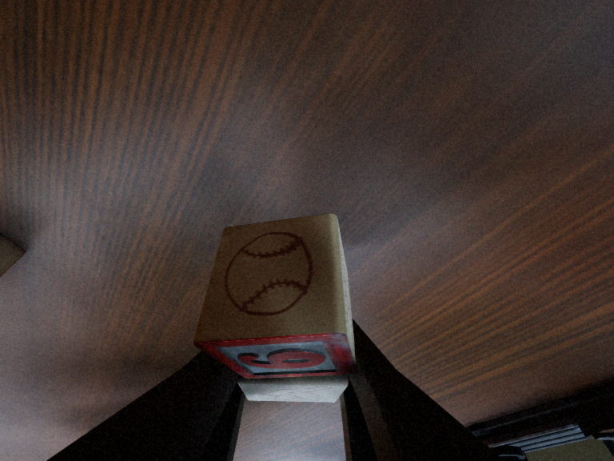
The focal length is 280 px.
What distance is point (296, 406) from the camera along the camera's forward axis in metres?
0.27

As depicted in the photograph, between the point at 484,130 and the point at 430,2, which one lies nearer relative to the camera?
the point at 430,2

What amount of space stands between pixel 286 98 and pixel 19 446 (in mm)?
548

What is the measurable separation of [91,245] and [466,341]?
0.734 ft

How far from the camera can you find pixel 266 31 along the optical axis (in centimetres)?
7.5

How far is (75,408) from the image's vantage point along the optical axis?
265mm

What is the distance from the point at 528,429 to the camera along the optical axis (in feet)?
0.87

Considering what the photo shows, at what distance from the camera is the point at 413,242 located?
12.6 cm

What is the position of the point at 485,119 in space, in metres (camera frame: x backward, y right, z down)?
(-0.091, 0.058, -0.036)

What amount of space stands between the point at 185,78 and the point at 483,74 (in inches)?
3.48

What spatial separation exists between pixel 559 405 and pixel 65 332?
0.40 m

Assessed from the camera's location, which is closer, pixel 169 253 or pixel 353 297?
pixel 169 253

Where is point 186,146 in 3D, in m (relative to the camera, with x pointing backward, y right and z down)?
(-0.096, -0.042, -0.029)

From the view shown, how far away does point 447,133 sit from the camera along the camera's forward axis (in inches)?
3.69

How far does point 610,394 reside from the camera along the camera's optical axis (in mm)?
234

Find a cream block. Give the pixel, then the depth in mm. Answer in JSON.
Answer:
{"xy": [287, 298], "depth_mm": 55}

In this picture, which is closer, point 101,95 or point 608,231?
point 101,95

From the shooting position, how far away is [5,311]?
16.0 centimetres
